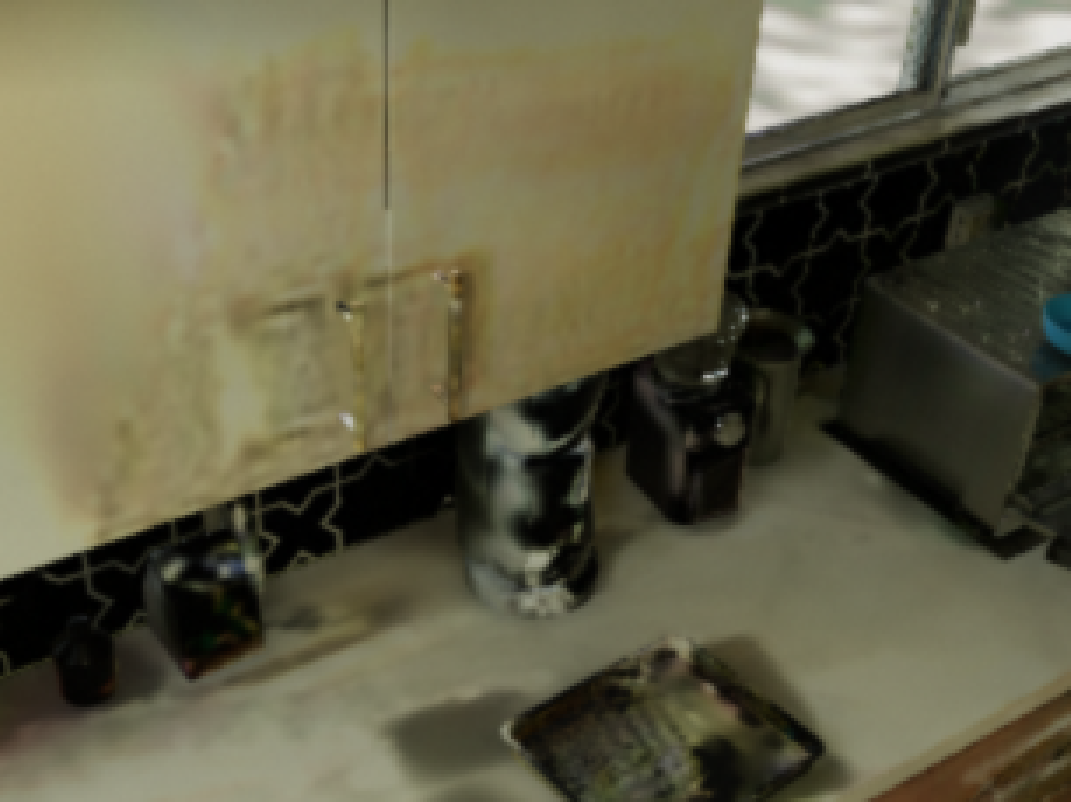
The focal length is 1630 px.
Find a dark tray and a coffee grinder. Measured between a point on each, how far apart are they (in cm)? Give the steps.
Dark tray: pixel (649, 800), depth ~ 174.0 cm
Coffee grinder: pixel (698, 471), depth ~ 205.1 cm
Offset across the image ~ 38.0 cm
Depth offset = 205.1 - 174.0 = 31.1 cm
Distance = sqrt(offset across the image**2 + depth offset**2) = sqrt(38.0**2 + 31.1**2) = 49.1 cm
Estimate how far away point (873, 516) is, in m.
2.149
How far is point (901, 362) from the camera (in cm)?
212.1
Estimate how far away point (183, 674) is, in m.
1.852
